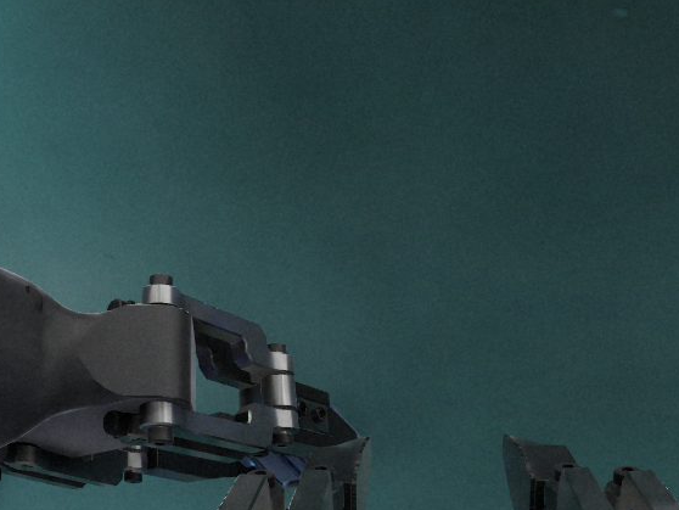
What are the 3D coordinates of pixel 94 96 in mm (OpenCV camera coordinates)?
(-117, -73, 353)

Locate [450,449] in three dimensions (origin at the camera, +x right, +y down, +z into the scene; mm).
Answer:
(46, 82, 317)

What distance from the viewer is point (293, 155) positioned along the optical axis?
13.19 inches

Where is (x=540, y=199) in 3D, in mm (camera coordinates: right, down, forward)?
(84, -23, 317)

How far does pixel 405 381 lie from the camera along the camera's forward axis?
0.322 metres

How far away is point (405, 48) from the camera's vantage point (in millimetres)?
330

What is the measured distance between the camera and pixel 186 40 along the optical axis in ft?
1.137

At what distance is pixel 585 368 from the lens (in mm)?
310

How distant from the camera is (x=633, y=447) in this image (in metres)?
0.305

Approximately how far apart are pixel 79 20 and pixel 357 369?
21.3 cm

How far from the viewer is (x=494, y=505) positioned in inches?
12.32

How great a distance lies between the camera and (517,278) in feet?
1.039

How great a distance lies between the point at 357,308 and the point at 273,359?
0.109m

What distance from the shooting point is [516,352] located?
1.034 ft
